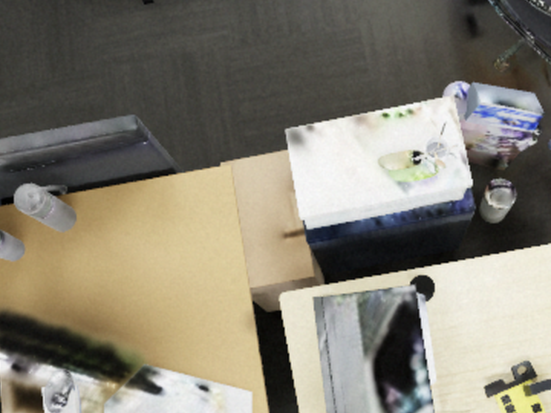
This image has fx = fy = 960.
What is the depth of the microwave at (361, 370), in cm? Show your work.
Real span: about 32.3 cm
Endpoints: (321, 375), (434, 362)
Span in the image = sqrt((434 - 321)^2 + (375 - 362)^2) = 114 px
Depth = focal length * real span / span in the image = 960 * 32.3 / 114 = 272.0 cm
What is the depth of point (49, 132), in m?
2.866
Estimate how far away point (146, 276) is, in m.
3.167
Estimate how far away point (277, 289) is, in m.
3.297
